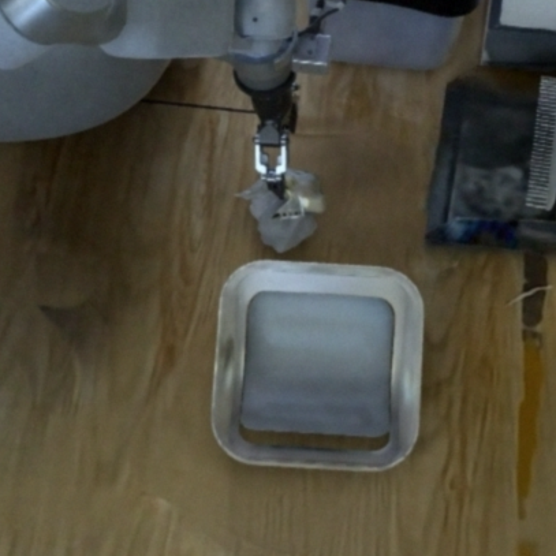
Work out how far the dustpan at pixel column 484, row 172 is from the camera's viewpoint.
The dustpan at pixel column 484, row 172 sits about 2.44 m away.
Find the real distance, not the image one, between the crumpled scrap at pixel column 290, row 224 and the dustpan at pixel column 484, row 172.
Estimated: 0.29 m.
For this image, determine the depth of the crumpled scrap at pixel column 290, row 224.
It's roughly 2.33 m from the lens.
